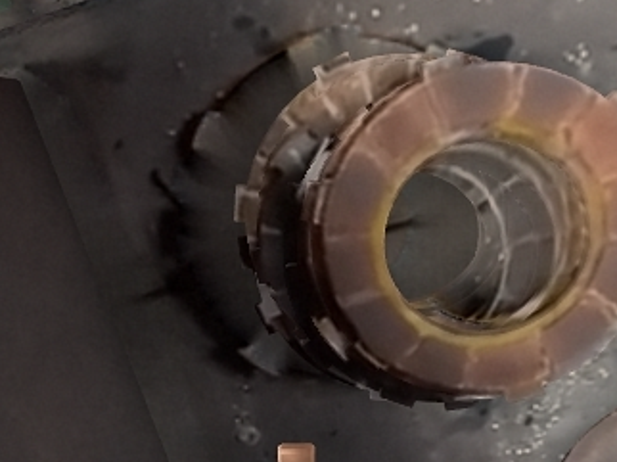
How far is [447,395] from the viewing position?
15.7 centimetres

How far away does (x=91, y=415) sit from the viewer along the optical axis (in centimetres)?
15.6

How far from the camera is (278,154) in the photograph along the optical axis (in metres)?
0.151

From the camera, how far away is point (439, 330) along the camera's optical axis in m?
0.149

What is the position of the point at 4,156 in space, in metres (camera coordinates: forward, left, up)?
(0.149, 0.084, 0.021)

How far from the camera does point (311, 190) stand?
0.142 m

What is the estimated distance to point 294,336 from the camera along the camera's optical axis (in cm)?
17.0

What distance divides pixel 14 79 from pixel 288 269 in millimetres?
103

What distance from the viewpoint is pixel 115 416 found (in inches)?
6.60

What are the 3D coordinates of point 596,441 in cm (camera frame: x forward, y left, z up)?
(17.7, -10.6, -7.7)

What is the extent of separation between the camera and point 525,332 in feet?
0.482

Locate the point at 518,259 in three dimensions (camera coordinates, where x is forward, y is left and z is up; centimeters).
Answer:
(15.3, -6.6, -0.9)

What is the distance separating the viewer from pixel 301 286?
0.152 meters
